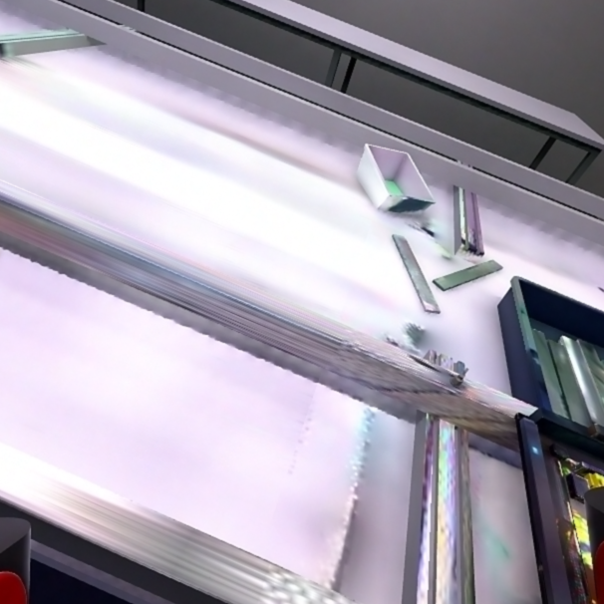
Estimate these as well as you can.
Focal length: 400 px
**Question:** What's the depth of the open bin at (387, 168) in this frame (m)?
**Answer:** 0.856 metres

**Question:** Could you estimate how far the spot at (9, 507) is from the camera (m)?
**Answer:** 0.204 metres

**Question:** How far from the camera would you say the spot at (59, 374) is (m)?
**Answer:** 0.334 metres

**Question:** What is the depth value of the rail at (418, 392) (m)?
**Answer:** 0.372 metres

